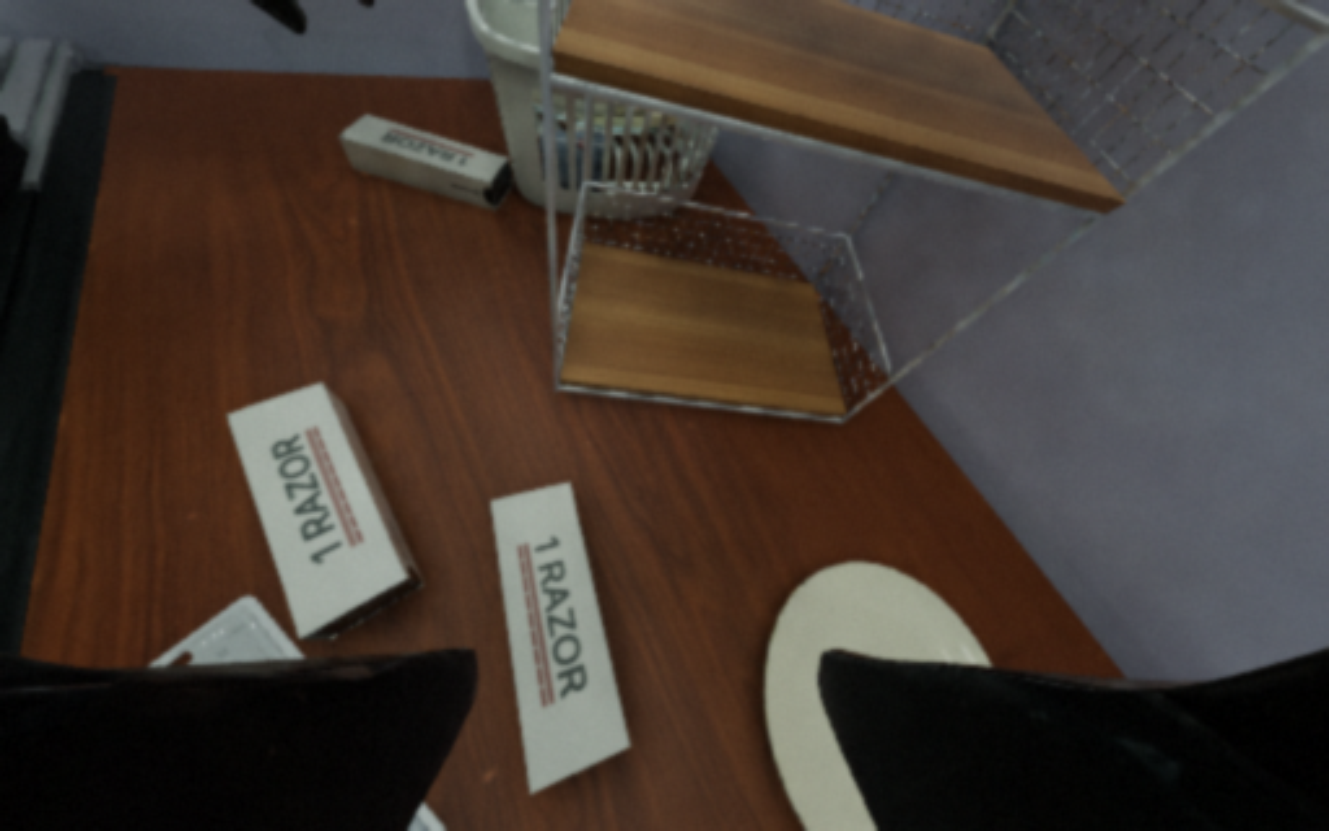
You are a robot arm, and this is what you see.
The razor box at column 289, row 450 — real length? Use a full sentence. The true length of the razor box at column 289, row 450, not its pixel size, is 6.6 in.
